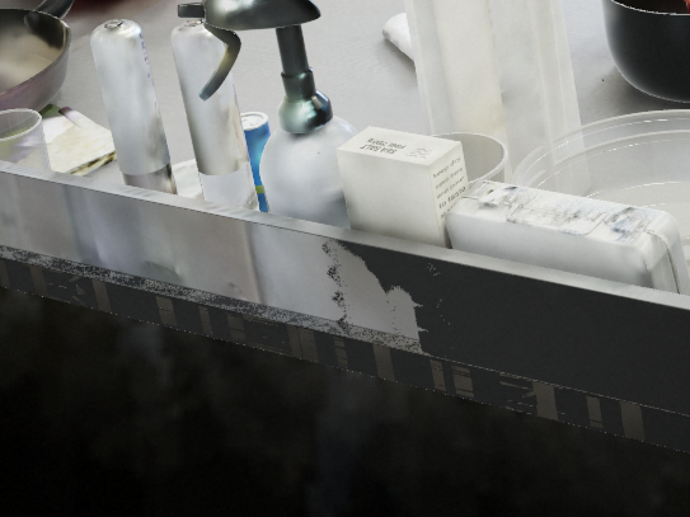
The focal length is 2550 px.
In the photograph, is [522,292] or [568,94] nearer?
[522,292]

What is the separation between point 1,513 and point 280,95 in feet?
2.087

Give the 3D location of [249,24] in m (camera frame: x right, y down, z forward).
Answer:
(-0.082, -0.201, 2.185)

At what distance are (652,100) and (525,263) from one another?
1.656 ft

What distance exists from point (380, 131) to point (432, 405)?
1.169 ft

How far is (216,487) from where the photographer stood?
8.877 feet

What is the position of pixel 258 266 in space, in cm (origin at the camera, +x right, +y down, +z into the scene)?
(-7.8, 0.7, 228.9)

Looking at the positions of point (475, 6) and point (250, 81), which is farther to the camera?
point (250, 81)

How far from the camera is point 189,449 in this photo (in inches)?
106.45

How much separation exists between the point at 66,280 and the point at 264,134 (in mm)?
237

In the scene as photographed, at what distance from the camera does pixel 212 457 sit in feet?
8.812

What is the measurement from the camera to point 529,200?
83.02 inches

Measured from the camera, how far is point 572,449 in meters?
2.340

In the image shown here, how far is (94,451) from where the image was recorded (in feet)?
9.236

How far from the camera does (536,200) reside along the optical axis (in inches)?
83.07

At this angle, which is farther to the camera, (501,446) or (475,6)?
(501,446)

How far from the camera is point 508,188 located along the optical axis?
2.135 metres

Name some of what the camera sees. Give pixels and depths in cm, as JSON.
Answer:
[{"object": "clear cup", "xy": [15, 139], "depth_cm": 245.3}]
